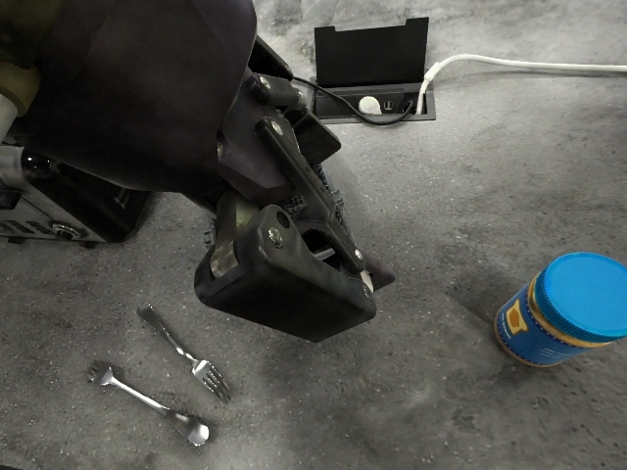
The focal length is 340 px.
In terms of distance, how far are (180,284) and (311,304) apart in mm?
424

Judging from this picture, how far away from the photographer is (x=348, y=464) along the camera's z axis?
349 mm

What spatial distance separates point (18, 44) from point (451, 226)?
0.478 metres

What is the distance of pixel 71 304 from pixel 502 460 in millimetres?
570

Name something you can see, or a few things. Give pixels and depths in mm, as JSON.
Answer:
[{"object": "utensil", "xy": [144, 307], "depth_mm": 462}, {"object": "black power cable", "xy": [407, 106], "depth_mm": 614}, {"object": "black outlet box", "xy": [364, 51], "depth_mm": 628}, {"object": "peanut butter jar", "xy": [518, 317], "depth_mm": 334}]

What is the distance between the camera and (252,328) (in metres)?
0.432

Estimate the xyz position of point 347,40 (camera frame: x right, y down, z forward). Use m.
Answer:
(0.061, -0.355, 0.623)

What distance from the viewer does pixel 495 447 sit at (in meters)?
0.343

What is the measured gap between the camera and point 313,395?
0.385 metres

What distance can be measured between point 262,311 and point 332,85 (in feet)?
2.165

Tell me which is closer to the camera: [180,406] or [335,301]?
[335,301]

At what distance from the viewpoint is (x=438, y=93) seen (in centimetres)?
60.7

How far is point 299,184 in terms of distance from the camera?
4.74 inches

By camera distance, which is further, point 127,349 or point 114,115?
point 127,349

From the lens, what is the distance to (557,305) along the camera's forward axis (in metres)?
0.279

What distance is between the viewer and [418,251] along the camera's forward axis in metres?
0.459

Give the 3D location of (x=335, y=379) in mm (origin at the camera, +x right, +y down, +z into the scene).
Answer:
(25, 166, 391)
